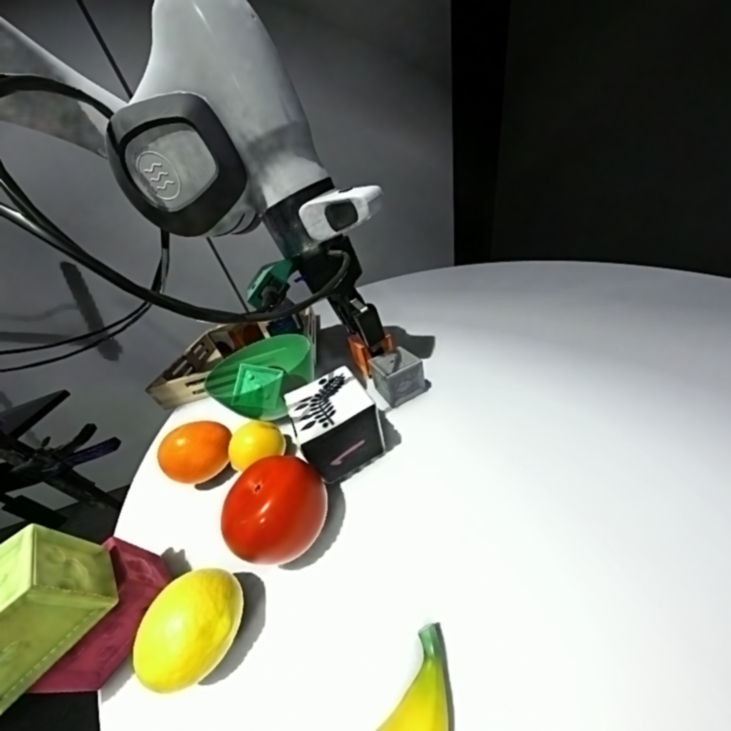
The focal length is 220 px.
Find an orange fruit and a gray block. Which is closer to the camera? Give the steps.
Orange fruit: pixel (187, 450), depth ≈ 23.4 cm
Gray block: pixel (403, 374), depth ≈ 28.4 cm
Compare the depths: 23.4 < 28.4
Answer: orange fruit
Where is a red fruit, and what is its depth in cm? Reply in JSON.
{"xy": [254, 511], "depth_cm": 15.1}
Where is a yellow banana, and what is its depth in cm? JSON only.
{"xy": [407, 714], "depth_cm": 10.5}
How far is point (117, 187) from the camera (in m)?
0.699
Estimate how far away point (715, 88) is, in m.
0.404
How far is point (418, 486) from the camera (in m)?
0.211
